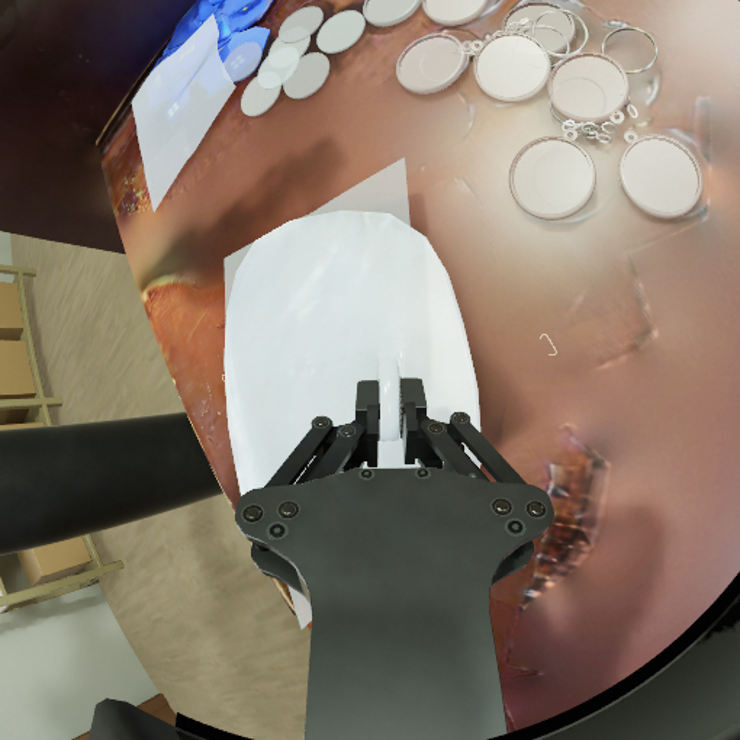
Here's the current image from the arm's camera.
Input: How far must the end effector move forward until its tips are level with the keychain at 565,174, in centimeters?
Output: Approximately 4.9 cm.
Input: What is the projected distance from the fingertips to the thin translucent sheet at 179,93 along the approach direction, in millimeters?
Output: 232 mm more.
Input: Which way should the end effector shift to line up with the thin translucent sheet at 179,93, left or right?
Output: Left!
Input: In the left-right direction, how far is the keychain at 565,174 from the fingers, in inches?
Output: Looks like 3.2 in right.
